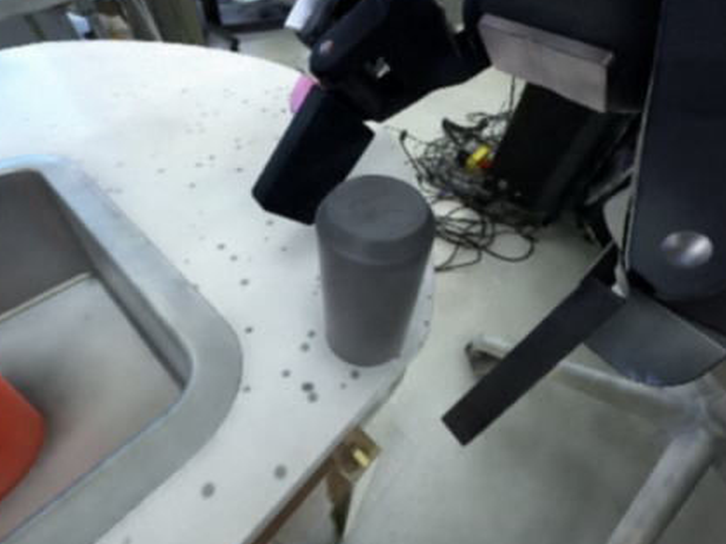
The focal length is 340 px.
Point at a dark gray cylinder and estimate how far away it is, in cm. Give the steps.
Position in the image: (364, 284)
Opposite edges: (319, 271), (426, 271)
Size in pixels = 426 - 319 = 107 px
Real size ≈ 2.5 cm
Depth = focal length × real size / size in pixels = 340 × 2.5 / 107 = 7.9 cm
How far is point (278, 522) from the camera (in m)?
0.089
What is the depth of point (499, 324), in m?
0.778
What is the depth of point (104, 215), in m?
0.145
